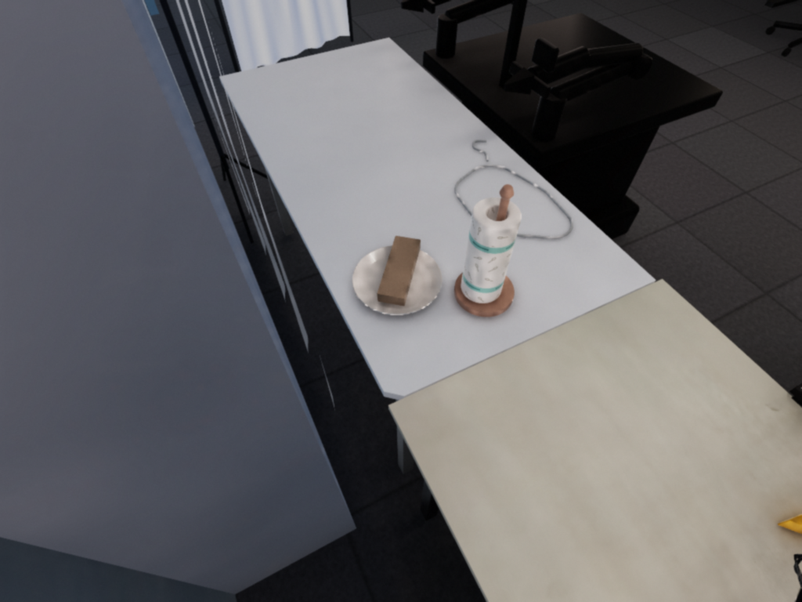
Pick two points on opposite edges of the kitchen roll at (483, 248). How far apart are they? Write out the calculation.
True size ~ 8.5 cm
Opposite edges: (467, 244), (510, 256)
Size in the image = sqrt((510 - 467)**2 + (256 - 244)**2) = 45 px
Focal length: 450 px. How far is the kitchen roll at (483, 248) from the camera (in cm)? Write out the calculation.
Depth = focal length * true size / size in the image = 450 * 8.5 / 45 = 85.0 cm
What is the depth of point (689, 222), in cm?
222.2
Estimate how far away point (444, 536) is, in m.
1.389
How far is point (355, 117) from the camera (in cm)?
143.4
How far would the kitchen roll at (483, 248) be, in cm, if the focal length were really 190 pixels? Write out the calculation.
Depth = focal length * true size / size in the image = 190 * 8.5 / 45 = 35.9 cm
